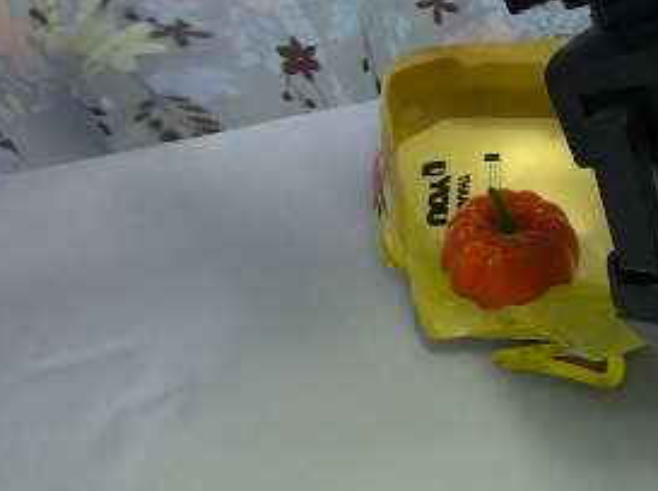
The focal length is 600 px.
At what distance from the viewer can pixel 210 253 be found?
18.71 inches

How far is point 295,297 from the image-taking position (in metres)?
0.425

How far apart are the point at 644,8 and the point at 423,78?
0.339m

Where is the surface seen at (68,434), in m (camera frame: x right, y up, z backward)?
(-0.145, -0.106, -0.389)

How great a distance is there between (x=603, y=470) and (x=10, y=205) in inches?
20.30

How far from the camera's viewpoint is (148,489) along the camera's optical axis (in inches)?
13.83

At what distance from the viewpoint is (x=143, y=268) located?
0.479m

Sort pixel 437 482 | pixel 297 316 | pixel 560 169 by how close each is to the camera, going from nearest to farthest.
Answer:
pixel 437 482
pixel 297 316
pixel 560 169

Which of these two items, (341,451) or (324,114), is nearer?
(341,451)

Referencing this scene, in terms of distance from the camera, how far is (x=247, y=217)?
0.497 metres

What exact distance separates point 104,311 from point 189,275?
0.191 feet

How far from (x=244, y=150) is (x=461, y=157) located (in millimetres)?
202

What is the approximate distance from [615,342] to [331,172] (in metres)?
0.288

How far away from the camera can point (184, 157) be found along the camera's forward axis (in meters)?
0.579

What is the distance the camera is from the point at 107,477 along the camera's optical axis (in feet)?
1.189

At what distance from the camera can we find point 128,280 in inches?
18.63

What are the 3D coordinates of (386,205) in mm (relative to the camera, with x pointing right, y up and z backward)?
(42, 29, -428)

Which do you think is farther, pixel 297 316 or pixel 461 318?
pixel 297 316

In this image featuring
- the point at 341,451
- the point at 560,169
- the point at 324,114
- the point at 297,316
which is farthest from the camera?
the point at 324,114

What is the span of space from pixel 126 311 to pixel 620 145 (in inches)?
14.43

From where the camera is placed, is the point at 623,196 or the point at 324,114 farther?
the point at 324,114

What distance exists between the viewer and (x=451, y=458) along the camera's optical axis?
32.0cm

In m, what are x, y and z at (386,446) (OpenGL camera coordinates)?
(0.033, -0.106, -0.334)
